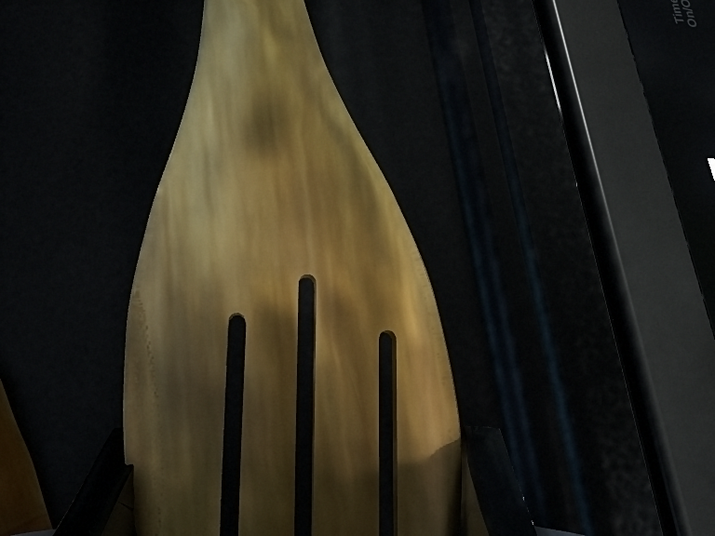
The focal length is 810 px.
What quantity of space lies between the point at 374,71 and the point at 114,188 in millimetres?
83

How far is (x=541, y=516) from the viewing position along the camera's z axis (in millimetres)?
194

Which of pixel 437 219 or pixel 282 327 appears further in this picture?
pixel 437 219

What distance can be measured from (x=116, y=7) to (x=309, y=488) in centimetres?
15.3

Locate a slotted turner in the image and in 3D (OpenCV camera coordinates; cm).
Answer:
(317,196), at (-0.7, -1.2, 14.0)

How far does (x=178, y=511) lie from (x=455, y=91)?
5.93 inches

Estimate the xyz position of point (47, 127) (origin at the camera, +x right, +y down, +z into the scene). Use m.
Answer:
(-0.089, -0.040, 0.230)

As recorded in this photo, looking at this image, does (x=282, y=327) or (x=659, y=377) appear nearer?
(x=282, y=327)

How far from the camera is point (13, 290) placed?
21.4 centimetres

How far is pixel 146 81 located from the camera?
0.235 metres

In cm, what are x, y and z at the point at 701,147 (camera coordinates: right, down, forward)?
(10.7, -3.8, 25.2)

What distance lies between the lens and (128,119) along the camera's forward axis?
0.231 meters

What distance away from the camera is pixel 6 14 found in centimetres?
24.3

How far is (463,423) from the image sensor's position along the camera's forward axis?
0.205m

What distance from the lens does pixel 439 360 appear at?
13.8 cm

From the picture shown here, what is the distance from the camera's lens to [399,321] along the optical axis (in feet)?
0.452

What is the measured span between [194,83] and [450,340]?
0.336 ft
